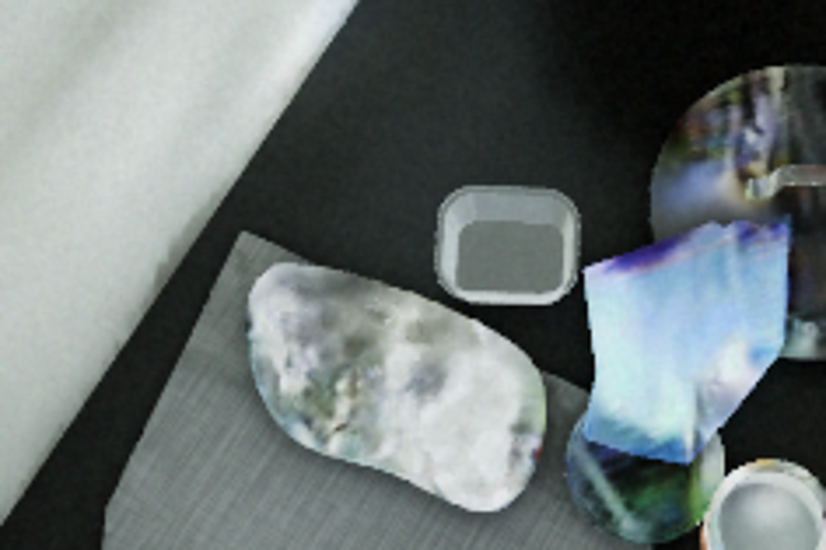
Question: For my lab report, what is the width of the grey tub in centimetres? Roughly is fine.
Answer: 9

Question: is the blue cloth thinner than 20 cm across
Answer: yes

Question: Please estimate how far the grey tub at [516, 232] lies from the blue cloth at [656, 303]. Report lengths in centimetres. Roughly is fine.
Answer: 12

